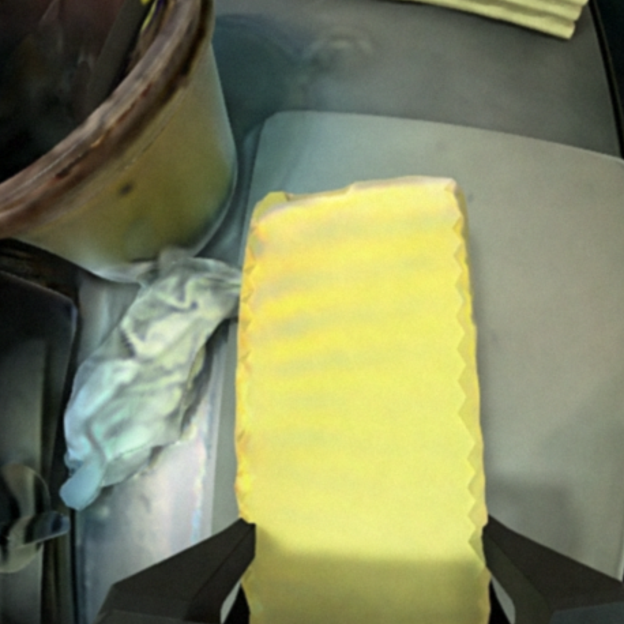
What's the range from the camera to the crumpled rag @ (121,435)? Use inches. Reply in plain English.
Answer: The z-distance from the camera to the crumpled rag @ (121,435) is 8 in.
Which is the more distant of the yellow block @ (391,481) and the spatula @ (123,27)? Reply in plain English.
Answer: For the yellow block @ (391,481) versus the spatula @ (123,27), the deeper object is the spatula.
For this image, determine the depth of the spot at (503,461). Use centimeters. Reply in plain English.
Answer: Seen from the camera, the spot at (503,461) lies at a depth of 20 cm.
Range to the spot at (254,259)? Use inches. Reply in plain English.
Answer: The camera sees the spot at (254,259) at a depth of 6 in.
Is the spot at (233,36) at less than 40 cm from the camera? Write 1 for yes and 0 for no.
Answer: 1
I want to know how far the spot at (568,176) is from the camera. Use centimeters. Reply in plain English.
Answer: From where the picture was taken, the spot at (568,176) is about 22 cm away.
